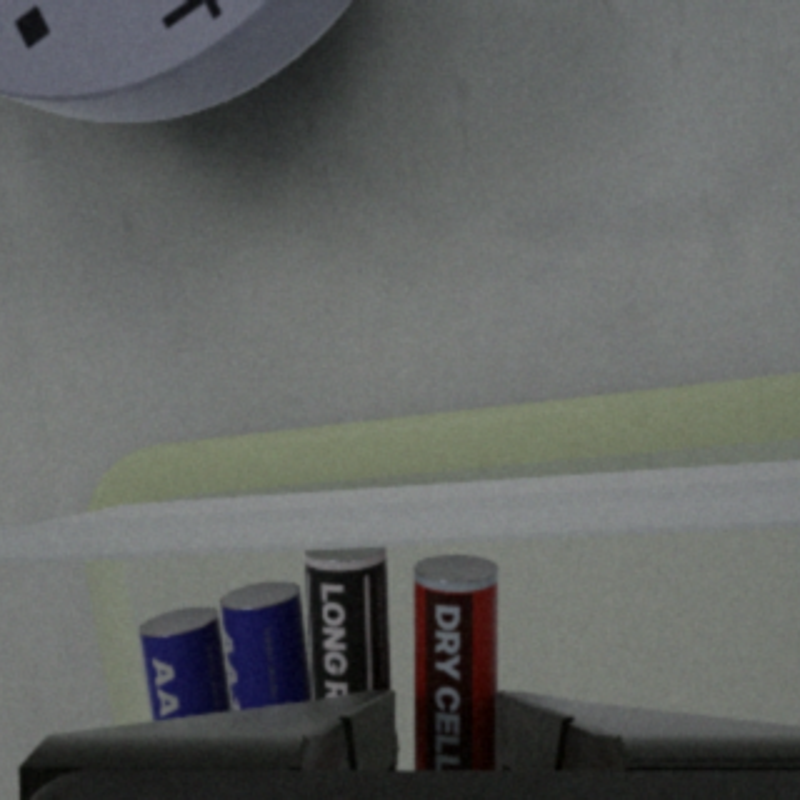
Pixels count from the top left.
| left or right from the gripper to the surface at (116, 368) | Left. |
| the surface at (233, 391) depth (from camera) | 5.9 inches. |
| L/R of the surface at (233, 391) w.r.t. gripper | Left. |
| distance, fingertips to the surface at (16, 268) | 4.8 inches. |
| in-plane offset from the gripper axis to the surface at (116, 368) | 2.5 inches left, 2.3 inches up. |
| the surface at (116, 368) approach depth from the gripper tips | 1.1 inches. |
